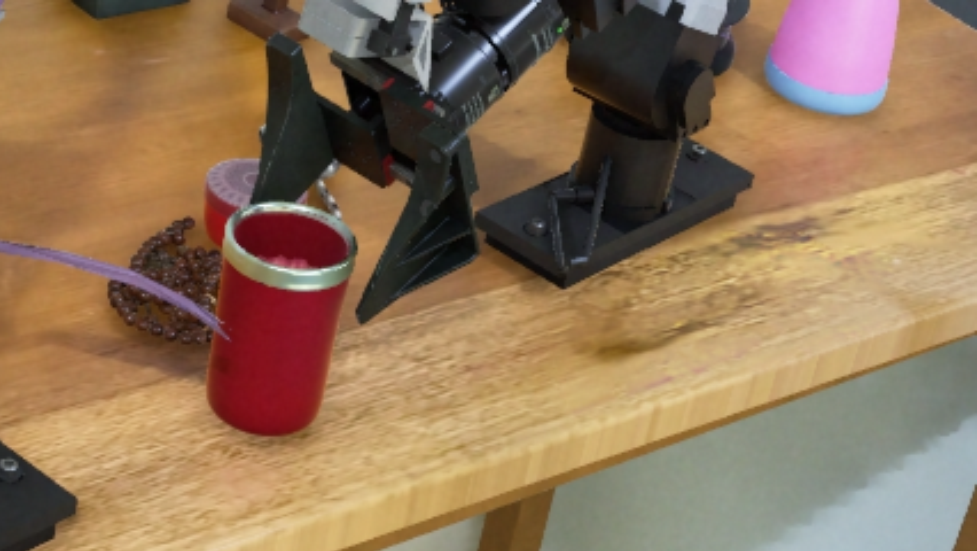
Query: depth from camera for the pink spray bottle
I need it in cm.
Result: 198 cm
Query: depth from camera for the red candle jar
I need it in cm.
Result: 150 cm
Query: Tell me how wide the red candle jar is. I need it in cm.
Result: 7 cm
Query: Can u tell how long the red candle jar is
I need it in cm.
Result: 13 cm
